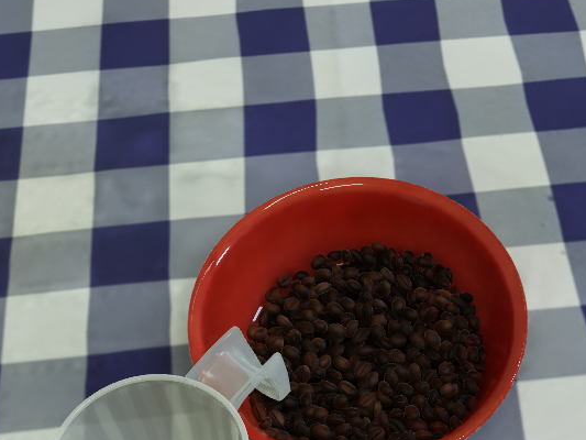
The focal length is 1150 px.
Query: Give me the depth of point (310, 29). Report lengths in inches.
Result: 29.2
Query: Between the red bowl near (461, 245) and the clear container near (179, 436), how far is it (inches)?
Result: 6.7
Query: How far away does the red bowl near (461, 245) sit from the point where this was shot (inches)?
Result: 23.1
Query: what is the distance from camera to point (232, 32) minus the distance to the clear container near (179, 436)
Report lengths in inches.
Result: 7.9
